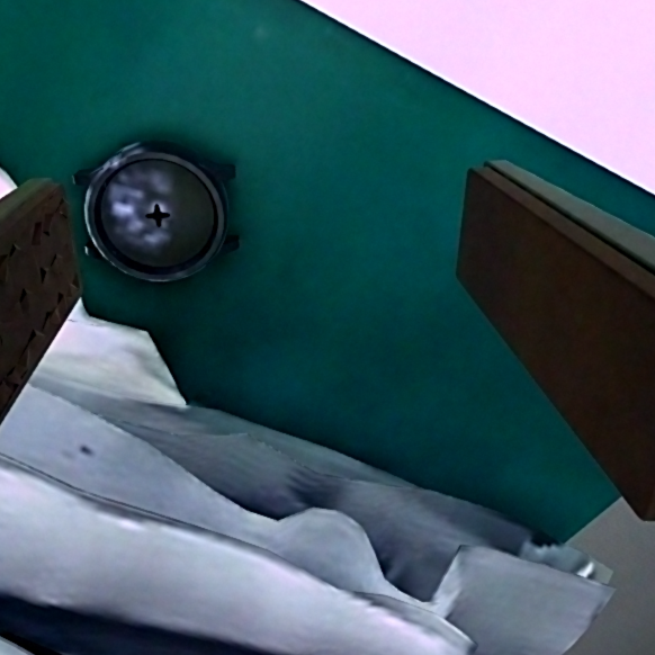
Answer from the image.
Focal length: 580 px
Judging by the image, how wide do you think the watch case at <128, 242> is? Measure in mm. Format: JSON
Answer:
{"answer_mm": 48}
